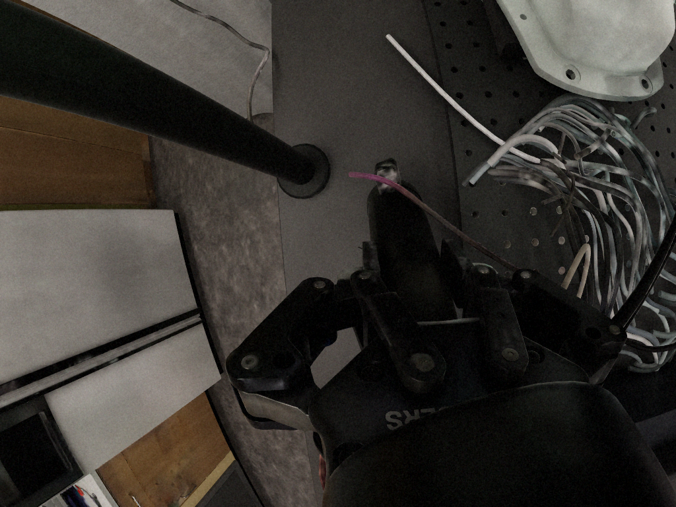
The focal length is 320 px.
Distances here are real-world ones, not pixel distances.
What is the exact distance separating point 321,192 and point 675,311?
40.2 centimetres

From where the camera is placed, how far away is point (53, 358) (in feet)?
2.106

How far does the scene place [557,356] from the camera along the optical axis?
79 millimetres

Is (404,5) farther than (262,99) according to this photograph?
No

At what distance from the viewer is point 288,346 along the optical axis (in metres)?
0.091

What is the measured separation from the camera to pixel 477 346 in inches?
3.49

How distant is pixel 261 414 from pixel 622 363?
34.9 centimetres

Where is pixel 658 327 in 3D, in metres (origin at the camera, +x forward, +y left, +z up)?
(0.204, -0.336, -0.077)

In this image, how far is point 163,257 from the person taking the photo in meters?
1.239

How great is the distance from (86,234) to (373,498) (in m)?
1.222

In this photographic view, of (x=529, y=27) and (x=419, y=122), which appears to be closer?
(x=529, y=27)

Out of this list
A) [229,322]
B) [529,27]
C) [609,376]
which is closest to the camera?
[529,27]

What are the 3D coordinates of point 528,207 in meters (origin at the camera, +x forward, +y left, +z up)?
(0.224, -0.155, 0.037)

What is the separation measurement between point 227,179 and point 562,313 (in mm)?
1454

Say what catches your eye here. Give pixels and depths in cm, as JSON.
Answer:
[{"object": "brown wooden panel", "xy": [23, 179], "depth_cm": 71.4}]

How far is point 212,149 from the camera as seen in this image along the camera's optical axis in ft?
0.482

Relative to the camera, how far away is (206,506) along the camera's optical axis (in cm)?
108.9

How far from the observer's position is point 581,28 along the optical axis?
0.408ft
